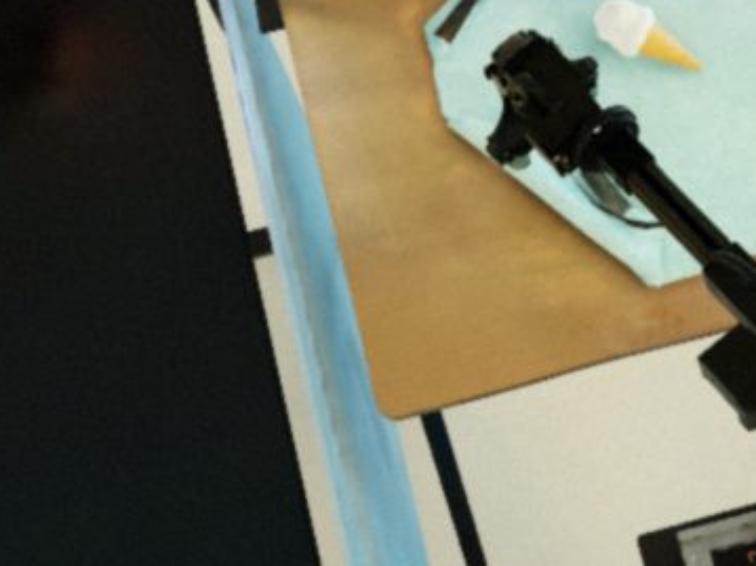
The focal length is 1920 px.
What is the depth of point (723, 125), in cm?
151.5
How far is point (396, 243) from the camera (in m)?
1.490
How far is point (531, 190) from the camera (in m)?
1.502
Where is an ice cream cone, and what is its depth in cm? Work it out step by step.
Pixel: (618, 24)
Edges: (600, 6), (687, 67)
Span in pixels = √((687 - 600)² + (67 - 6)²) = 106 px
Physical span ≈ 8.5 cm
Distance from the camera = focal length · physical span / span in pixels = 1920 · 8.5 / 106 = 154.0 cm
